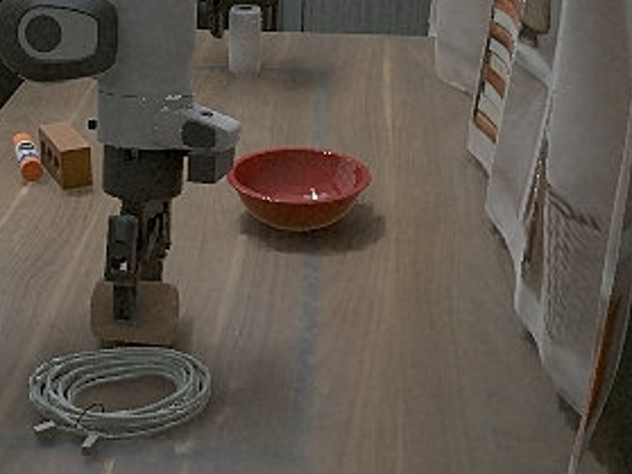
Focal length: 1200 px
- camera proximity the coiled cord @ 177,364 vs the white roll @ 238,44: coiled cord
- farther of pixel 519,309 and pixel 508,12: pixel 508,12
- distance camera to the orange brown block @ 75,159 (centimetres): 146
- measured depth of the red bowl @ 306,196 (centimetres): 146
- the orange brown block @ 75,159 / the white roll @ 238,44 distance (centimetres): 49
